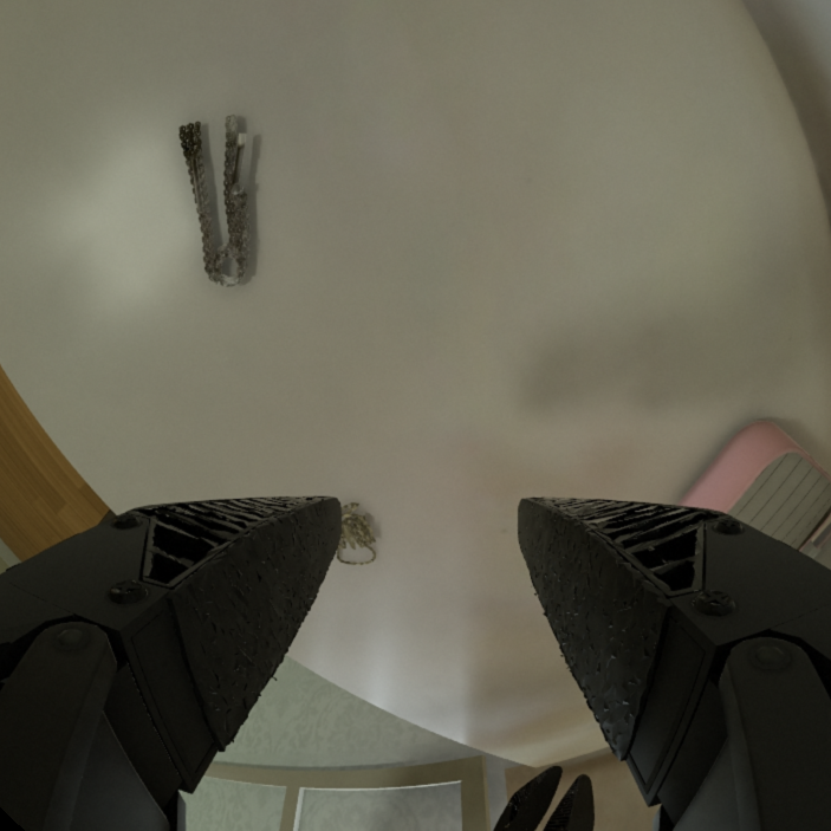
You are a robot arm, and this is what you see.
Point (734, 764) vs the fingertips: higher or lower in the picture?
Point (734, 764) is lower in the picture.

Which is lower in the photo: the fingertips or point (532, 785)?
In the photo, point (532, 785) appears lower than the fingertips.

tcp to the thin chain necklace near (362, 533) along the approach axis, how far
The thin chain necklace near (362, 533) is 8.4cm ahead.

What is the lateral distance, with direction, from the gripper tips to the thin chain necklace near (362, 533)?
3.4cm left or so.

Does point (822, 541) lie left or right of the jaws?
It's right for point (822, 541).

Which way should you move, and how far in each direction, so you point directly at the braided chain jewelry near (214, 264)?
That's 8.2cm left and 7.8cm up.

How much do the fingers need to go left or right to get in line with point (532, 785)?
8.5cm right.

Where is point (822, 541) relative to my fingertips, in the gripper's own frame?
Move 24.3cm right, 6.8cm down and 6.8cm forward.

